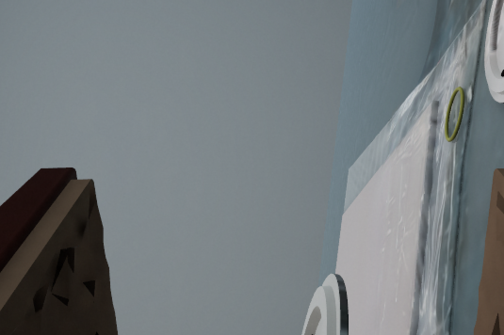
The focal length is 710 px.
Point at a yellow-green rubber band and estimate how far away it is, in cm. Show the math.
Position in the image: (462, 90)
Edges: (449, 141), (460, 86)
Span in pixels = √((460 - 449)² + (141 - 86)²) = 56 px
Physical span ≈ 3.3 cm
Distance from the camera = focal length × physical span / span in pixels = 710 × 3.3 / 56 = 41.8 cm
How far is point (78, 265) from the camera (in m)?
0.063
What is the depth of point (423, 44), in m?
0.568
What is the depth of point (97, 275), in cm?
6.9
